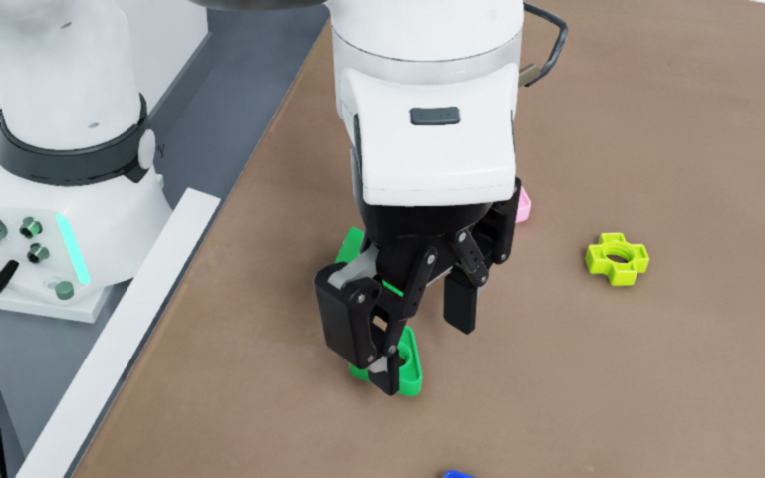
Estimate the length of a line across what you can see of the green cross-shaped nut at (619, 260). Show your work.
Real span ≈ 4.3 cm
Opposite edges: (591, 245), (641, 272)
Span in the image = √((641 - 591)² + (272 - 245)²) = 57 px
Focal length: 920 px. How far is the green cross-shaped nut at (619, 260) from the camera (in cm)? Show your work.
Distance from the camera = focal length · real span / span in the image = 920 · 4.3 / 57 = 69.4 cm
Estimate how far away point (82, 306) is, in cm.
80.1
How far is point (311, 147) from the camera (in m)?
0.79
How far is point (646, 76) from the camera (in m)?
0.90
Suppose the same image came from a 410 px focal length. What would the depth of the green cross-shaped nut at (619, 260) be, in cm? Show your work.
Distance from the camera = focal length · real span / span in the image = 410 · 4.3 / 57 = 30.9 cm
